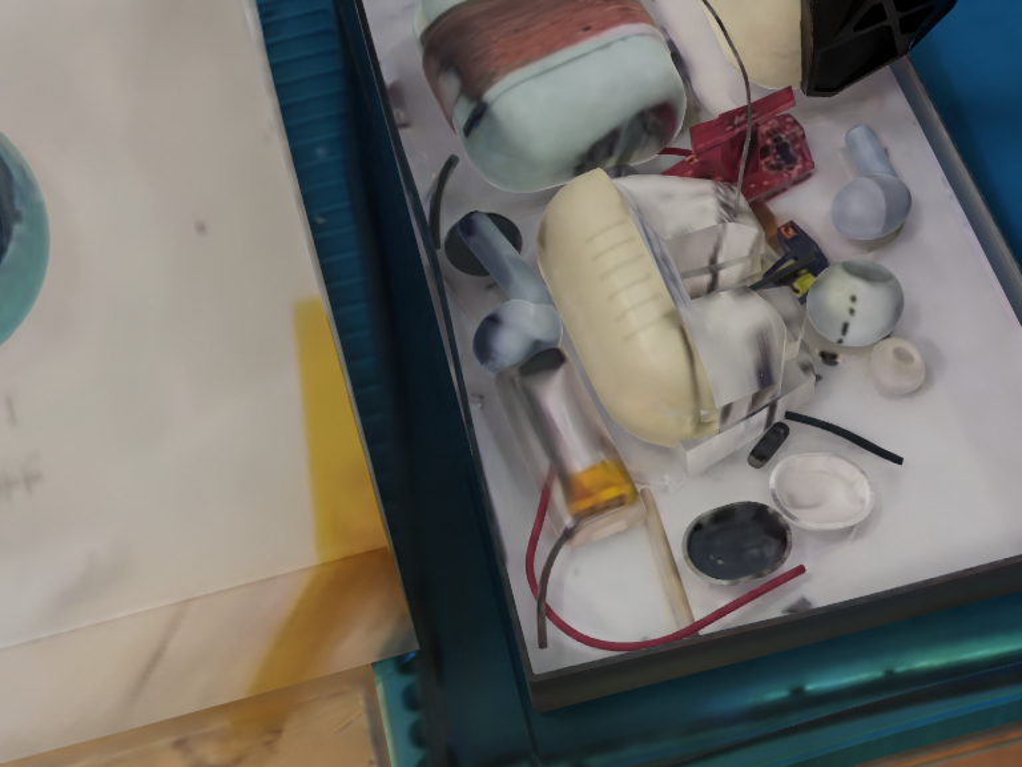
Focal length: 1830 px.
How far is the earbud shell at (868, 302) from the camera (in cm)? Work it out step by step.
Real size ≈ 1.7 cm
Edge pixels: (806, 302), (904, 302)
Size in pixels = 904 − 806 = 98 px
Depth = focal length × real size / size in pixels = 1830 × 1.7 / 98 = 31.7 cm
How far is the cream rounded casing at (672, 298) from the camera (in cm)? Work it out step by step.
Real size ≈ 5.4 cm
Edge pixels: (612, 178), (746, 443)
Size in pixels = √((746 − 612)² + (443 − 178)²) = 297 px
Depth = focal length × real size / size in pixels = 1830 × 5.4 / 297 = 33.3 cm
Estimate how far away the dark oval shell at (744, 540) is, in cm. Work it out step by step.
Real size ≈ 1.8 cm
Edge pixels: (685, 560), (788, 526)
Size in pixels = √((788 − 685)² + (560 − 526)²) = 108 px
Depth = focal length × real size / size in pixels = 1830 × 1.8 / 108 = 30.5 cm
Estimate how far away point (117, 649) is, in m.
0.275
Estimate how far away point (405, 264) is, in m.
0.343
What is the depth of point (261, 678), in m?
0.292
